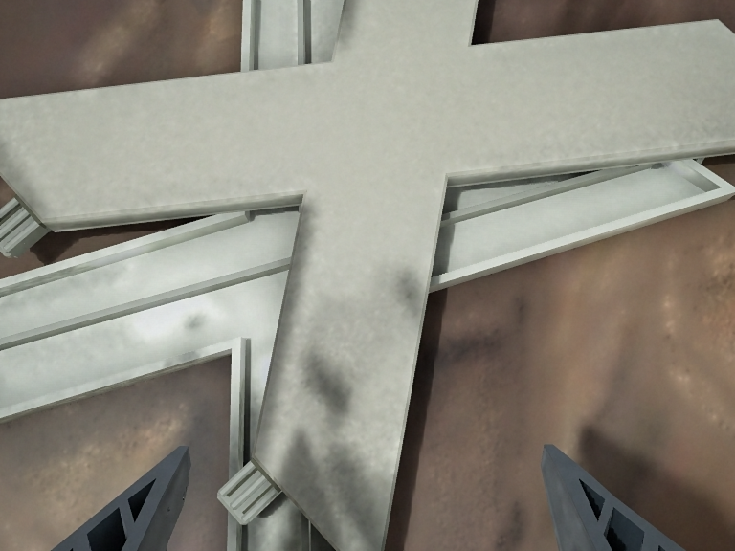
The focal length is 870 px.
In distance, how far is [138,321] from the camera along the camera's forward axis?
20.8 centimetres

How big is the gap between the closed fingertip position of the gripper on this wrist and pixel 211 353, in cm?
7.1

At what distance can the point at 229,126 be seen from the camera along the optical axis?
20.2 cm

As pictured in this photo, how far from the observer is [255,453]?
187 millimetres

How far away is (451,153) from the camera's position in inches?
7.91

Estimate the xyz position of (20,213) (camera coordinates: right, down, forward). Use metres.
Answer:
(-0.079, -0.014, 0.199)

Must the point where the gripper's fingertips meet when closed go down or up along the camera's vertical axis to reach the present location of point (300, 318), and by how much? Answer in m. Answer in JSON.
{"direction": "up", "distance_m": 0.019}

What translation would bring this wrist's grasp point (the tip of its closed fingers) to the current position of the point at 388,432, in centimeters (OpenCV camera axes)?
(0.5, 0.5, 4.8)

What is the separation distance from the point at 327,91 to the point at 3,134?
0.248 feet

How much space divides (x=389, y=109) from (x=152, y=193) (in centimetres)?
5.8

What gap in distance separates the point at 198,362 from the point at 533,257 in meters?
0.083

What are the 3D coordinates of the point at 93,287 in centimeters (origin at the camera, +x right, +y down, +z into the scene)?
(-6.6, 0.3, 21.0)

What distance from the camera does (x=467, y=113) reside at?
20.3cm

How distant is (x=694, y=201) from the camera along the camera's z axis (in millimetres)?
208

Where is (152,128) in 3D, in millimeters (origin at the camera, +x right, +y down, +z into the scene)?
(-50, -34, 202)

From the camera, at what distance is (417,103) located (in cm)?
20.4

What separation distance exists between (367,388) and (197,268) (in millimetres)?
53

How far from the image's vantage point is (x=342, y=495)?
0.185 metres

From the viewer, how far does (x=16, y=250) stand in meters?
0.200

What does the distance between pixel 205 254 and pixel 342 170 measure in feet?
0.132

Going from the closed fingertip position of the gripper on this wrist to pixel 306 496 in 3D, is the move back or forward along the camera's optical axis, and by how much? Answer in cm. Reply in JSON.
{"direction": "forward", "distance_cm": 4.5}

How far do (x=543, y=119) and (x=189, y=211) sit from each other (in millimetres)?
85
